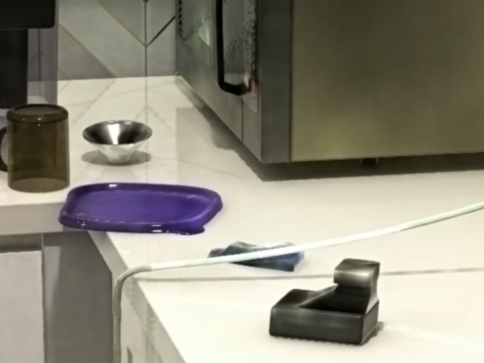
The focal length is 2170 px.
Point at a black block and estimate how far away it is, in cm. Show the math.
Position in the image: (344, 320)
Edges: (285, 294), (379, 304)
Apparent size = √((379 − 285)² + (304 − 294)²) = 95 px
Real size ≈ 8.8 cm
Depth = focal length × real size / apparent size = 2170 × 8.8 / 95 = 201.0 cm
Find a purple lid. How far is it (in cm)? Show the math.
Position in the image: (85, 201)
Edges: (63, 205), (219, 210)
Apparent size = √((219 − 63)² + (210 − 205)²) = 156 px
Real size ≈ 17.2 cm
Depth = focal length × real size / apparent size = 2170 × 17.2 / 156 = 239.3 cm
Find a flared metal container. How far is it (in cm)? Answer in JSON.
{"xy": [113, 136], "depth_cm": 262.1}
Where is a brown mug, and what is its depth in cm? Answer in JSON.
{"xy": [33, 130], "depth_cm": 244.3}
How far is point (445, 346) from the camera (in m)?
1.964
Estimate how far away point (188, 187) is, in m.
2.460
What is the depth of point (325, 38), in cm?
247.7
